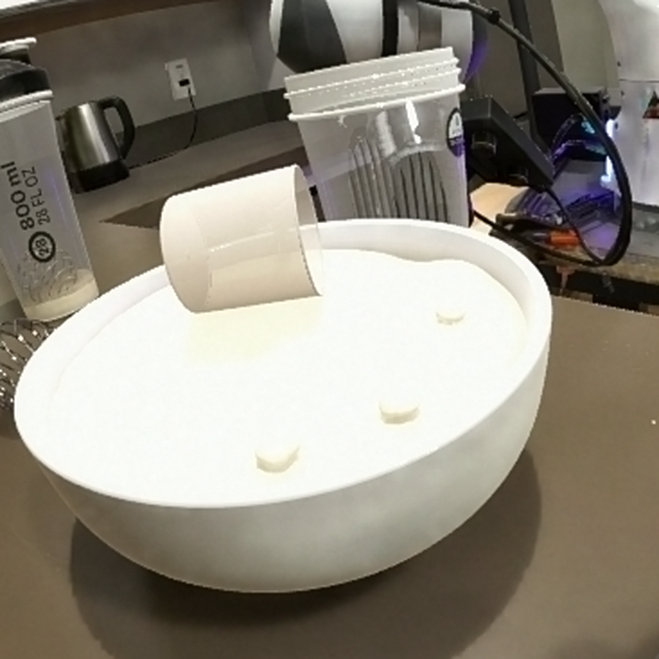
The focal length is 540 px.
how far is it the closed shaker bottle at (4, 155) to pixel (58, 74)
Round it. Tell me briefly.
About 110 centimeters, straight-line.
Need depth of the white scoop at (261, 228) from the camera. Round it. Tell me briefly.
Roughly 16 centimeters from the viewpoint.
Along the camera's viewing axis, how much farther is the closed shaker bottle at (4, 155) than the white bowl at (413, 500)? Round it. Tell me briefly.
by 22 centimeters
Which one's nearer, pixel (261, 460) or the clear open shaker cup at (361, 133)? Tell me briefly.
Pixel (261, 460), by the look of it.
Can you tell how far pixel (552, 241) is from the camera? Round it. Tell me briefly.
Approximately 60 centimeters.
